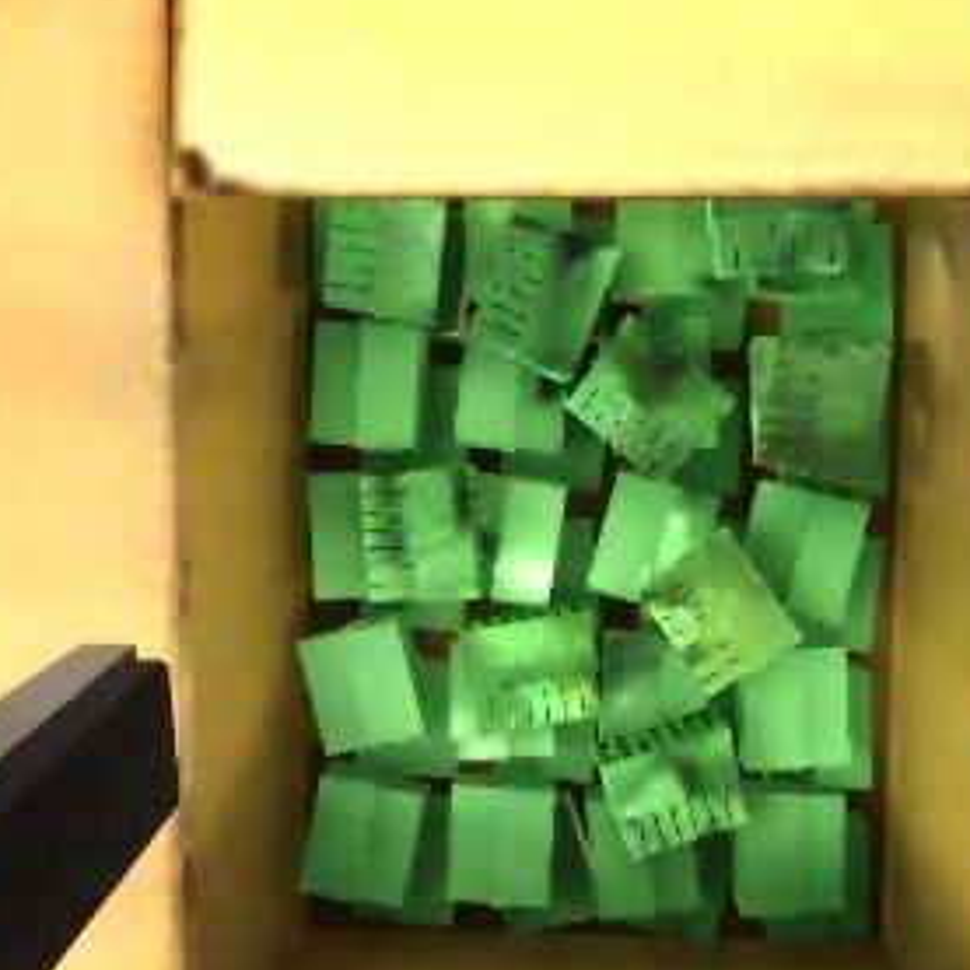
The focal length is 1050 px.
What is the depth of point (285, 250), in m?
0.21
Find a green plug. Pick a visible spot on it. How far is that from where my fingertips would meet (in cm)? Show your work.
Where the fingertips would meet: pixel (589, 742), depth ≈ 8.0 cm
Green plug: pixel (663, 761), depth ≈ 19.9 cm
Ahead = object depth - fingertip depth = 19.9 - 8.0 = 11.9 cm
Right of the fingertips ≈ 1.6 cm
Down from the fingertips ≈ 2.6 cm
Total distance = sqrt(ahead^2 + right^2 + down^2) = sqrt(11.9^2 + 1.6^2 + 2.6^2) = 12.3 cm
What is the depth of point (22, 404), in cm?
15.8
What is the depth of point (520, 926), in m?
0.23
